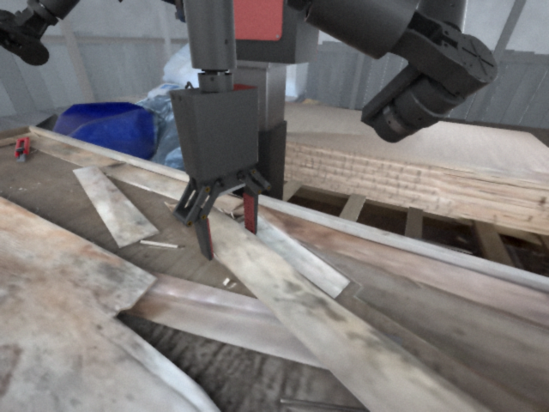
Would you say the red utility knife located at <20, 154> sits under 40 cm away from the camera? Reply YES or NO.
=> NO.
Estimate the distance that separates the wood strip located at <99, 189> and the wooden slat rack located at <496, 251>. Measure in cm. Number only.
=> 175.8
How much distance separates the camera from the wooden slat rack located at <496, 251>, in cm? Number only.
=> 135.9
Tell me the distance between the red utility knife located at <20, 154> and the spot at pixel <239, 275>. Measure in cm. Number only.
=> 79.0
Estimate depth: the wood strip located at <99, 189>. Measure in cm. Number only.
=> 57.3
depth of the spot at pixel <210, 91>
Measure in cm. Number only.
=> 27.1
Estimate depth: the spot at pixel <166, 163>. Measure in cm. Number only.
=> 180.9
